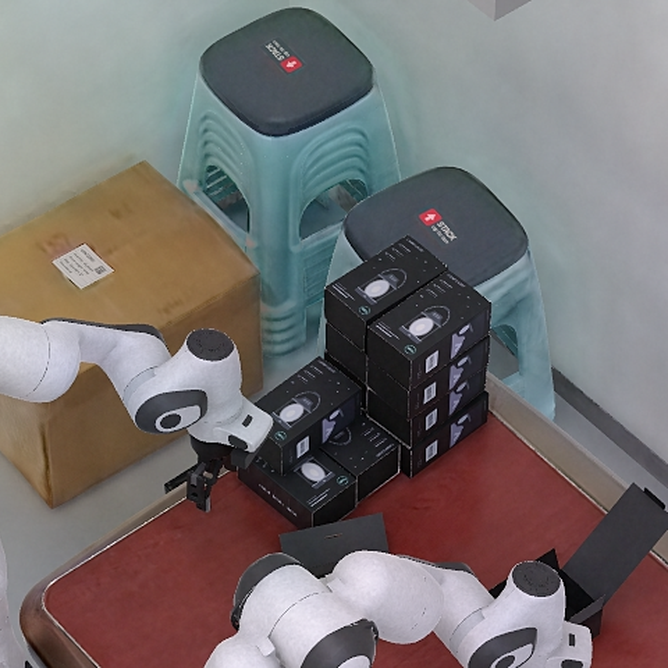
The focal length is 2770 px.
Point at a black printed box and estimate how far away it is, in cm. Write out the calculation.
Position in the image: (327, 402)
Edge pixels: (280, 384), (325, 443)
Span in the image = √((325 − 280)² + (443 − 384)²) = 74 px
Real span ≈ 12.2 cm
Depth = focal length × real span / span in the image = 2770 × 12.2 / 74 = 456.7 cm
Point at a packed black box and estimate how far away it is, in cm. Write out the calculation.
Position in the image: (297, 494)
Edge pixels: (277, 511), (325, 453)
Span in the image = √((325 − 277)² + (511 − 453)²) = 75 px
Real span ≈ 12.3 cm
Depth = focal length × real span / span in the image = 2770 × 12.3 / 75 = 454.3 cm
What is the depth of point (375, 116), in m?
5.53
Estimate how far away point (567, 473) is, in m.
4.60
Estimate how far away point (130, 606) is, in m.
4.43
